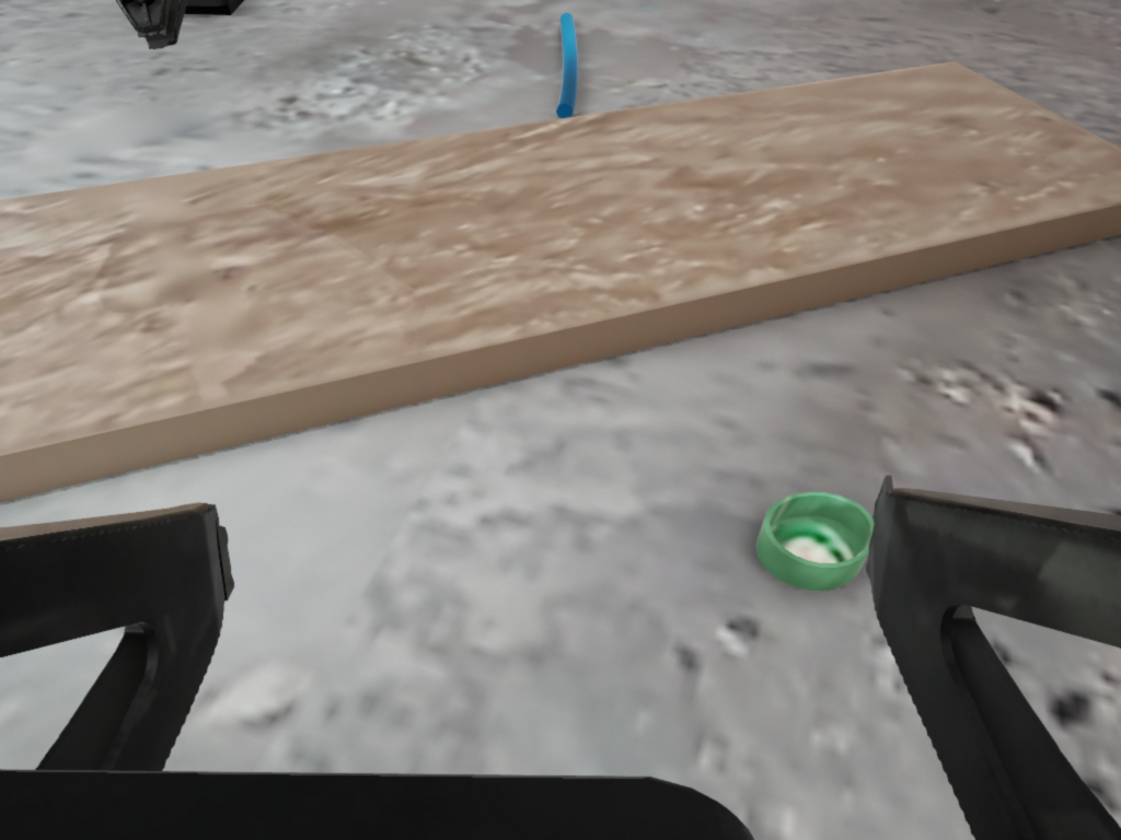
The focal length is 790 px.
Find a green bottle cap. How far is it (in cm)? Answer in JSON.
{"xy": [802, 535], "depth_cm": 24.2}
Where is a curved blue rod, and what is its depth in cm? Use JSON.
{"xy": [569, 82], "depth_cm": 46.7}
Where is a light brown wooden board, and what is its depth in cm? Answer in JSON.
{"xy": [856, 168], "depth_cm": 37.6}
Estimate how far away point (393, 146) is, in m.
0.381
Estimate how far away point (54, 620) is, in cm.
6.6
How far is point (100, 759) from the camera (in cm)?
7.7
